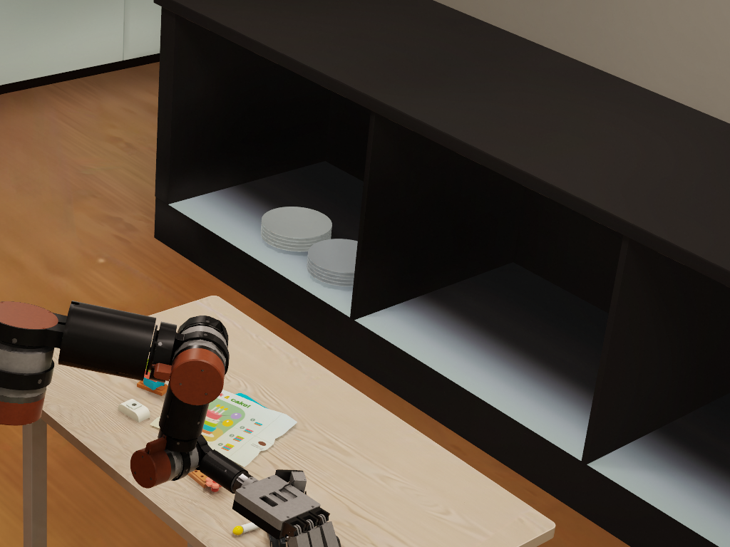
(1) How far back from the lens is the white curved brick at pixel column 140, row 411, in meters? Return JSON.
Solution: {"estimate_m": 3.30}
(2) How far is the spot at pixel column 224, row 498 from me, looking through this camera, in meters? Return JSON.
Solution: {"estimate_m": 3.09}
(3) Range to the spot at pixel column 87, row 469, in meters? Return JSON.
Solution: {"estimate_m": 4.40}
